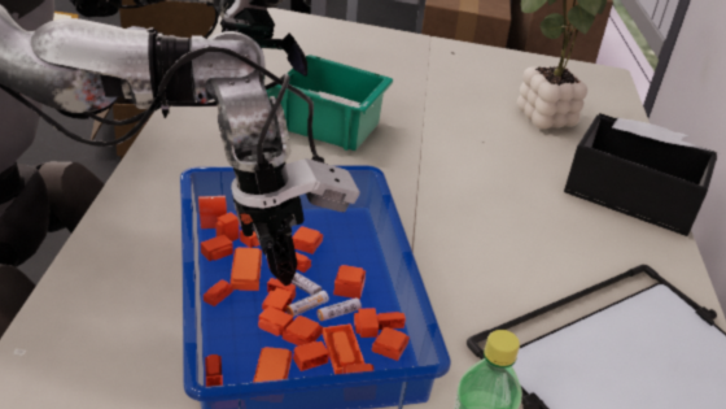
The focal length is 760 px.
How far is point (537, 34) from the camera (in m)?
2.116
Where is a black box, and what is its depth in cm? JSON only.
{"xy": [608, 161], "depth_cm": 109.7}
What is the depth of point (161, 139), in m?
1.078
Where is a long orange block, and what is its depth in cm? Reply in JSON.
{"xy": [339, 346], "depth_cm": 80.8}
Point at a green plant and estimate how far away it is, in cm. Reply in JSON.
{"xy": [559, 99], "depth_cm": 126.7}
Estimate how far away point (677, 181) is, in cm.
107.5
